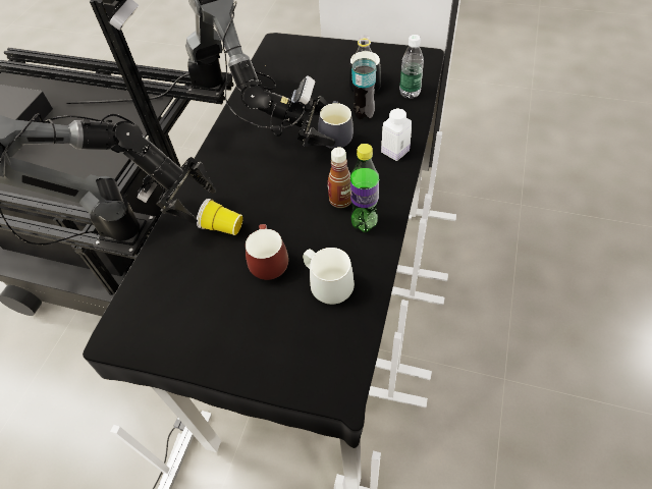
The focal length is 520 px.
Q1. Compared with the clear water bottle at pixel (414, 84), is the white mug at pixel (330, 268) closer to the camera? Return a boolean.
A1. True

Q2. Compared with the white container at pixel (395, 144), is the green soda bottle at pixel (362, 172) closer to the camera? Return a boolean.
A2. True

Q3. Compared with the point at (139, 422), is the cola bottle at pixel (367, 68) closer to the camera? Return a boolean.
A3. True

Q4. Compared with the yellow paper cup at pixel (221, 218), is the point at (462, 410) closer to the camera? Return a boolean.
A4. False

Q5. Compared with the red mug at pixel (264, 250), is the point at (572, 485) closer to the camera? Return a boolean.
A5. False

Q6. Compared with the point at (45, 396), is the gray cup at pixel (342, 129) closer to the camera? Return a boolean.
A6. True

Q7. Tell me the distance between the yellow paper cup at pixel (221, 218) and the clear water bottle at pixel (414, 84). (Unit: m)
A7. 0.67

